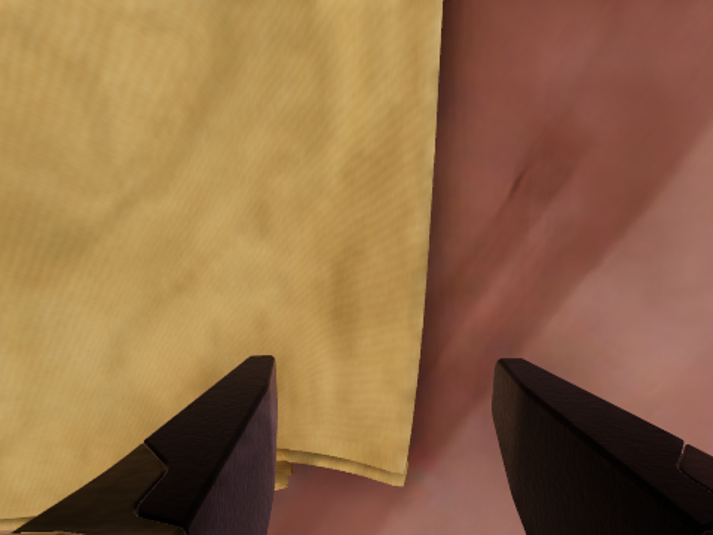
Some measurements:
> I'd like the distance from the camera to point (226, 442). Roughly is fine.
Its depth is about 7cm.
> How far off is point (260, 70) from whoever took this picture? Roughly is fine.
It's roughly 10cm from the lens.
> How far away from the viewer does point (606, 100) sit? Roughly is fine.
11cm or so.
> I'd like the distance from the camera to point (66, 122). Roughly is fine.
Close to 11cm.
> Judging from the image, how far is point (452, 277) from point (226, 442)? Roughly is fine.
It's about 6cm.
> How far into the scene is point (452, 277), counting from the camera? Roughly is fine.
13cm, roughly.
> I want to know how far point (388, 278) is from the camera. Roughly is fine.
Roughly 12cm from the viewpoint.
